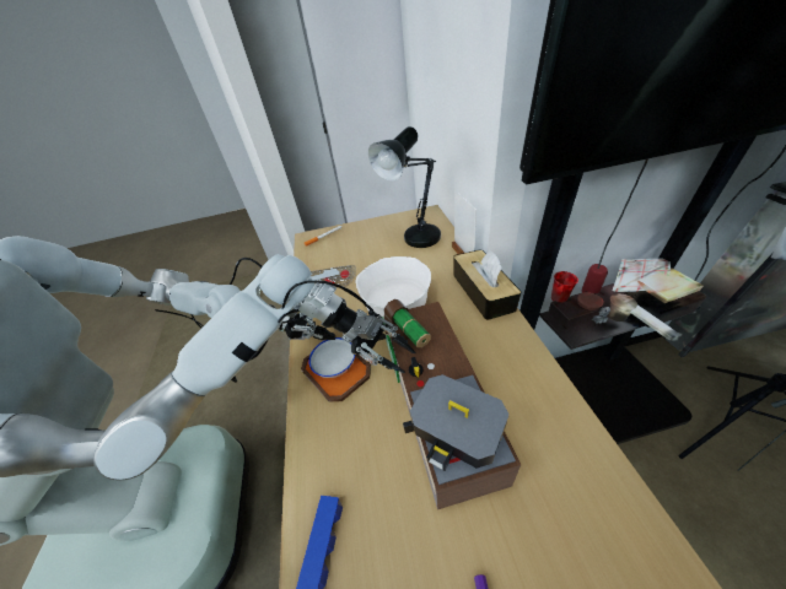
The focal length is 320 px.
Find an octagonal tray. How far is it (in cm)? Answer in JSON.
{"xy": [357, 376], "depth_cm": 82.8}
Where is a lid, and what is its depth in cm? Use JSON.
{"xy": [485, 420], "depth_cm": 55.5}
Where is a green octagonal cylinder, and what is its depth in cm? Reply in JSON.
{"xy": [418, 331], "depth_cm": 72.7}
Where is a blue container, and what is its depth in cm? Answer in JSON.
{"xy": [311, 572], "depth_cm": 53.3}
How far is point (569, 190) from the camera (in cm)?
83.8
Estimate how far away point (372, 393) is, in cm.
79.5
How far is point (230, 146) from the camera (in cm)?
191.5
